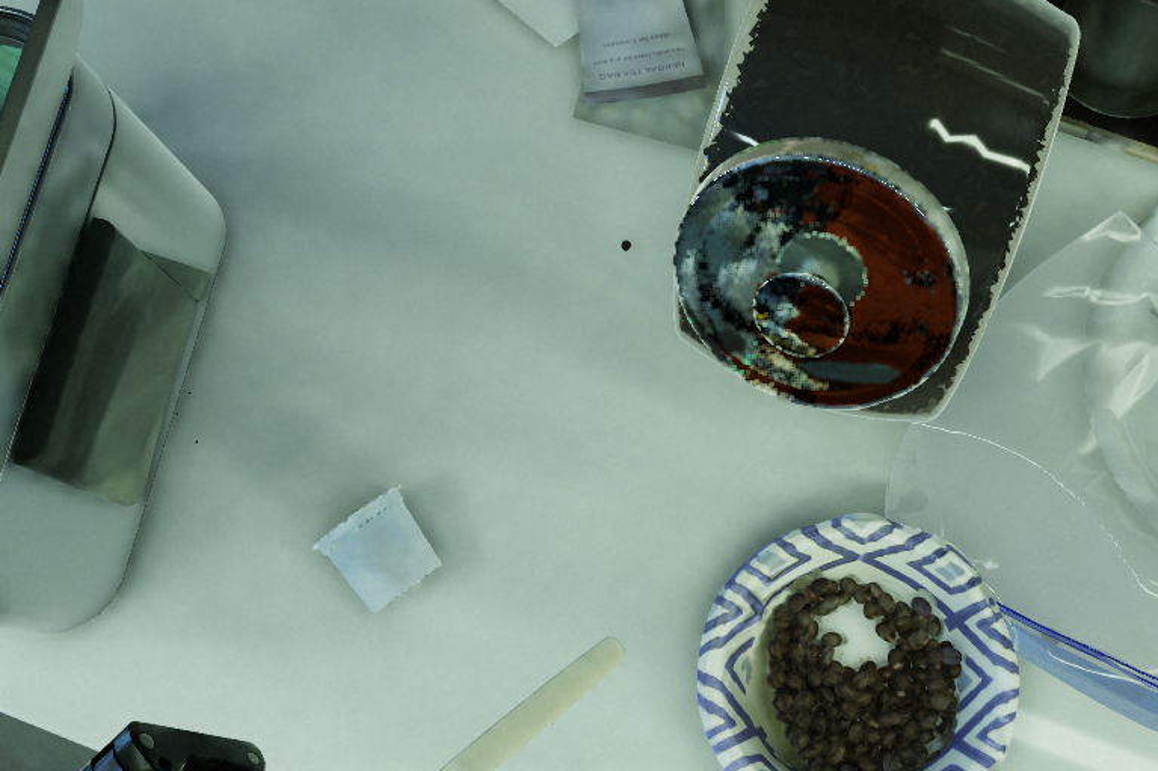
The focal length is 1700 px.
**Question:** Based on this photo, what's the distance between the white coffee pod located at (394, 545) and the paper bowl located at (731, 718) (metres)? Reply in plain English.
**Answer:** Measured point to point, the white coffee pod located at (394, 545) and the paper bowl located at (731, 718) are 0.181 m apart.

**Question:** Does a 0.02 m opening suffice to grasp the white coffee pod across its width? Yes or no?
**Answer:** No.

